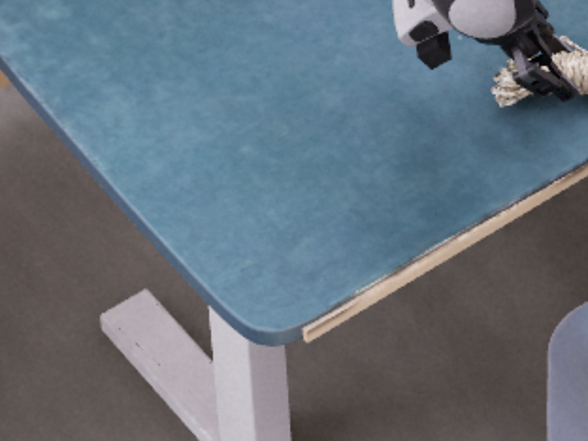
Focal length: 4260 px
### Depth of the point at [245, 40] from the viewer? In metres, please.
The point at [245, 40] appears at a camera distance of 4.44 m.

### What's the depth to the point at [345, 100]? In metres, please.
The range from the camera to the point at [345, 100] is 4.39 m.

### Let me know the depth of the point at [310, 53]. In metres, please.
Relative to the camera, the point at [310, 53] sits at a depth of 4.43 m.

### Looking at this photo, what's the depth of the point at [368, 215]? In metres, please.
In camera coordinates, the point at [368, 215] has a depth of 4.29 m.

